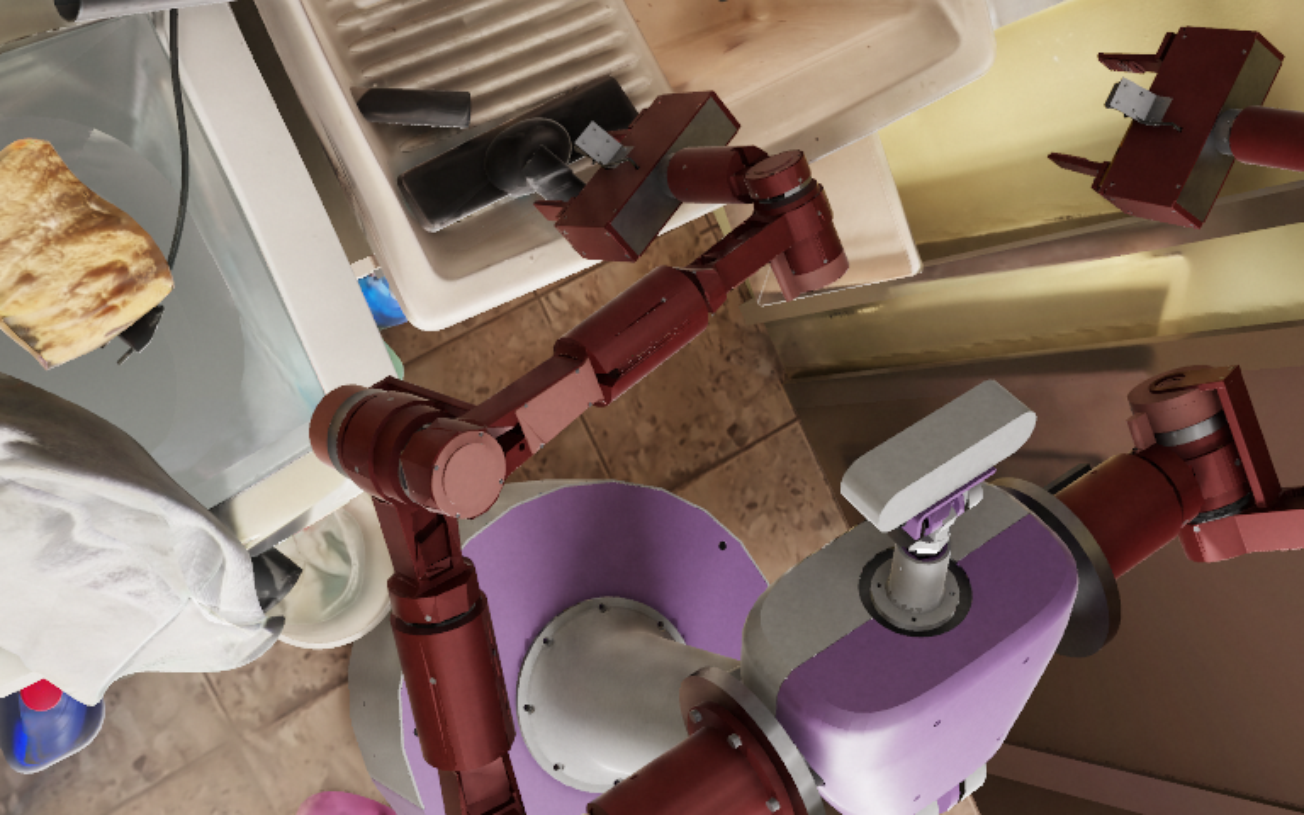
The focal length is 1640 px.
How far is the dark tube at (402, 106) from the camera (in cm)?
150.9
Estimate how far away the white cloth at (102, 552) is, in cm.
133.3
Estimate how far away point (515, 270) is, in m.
1.575
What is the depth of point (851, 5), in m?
1.883
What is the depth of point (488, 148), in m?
1.564
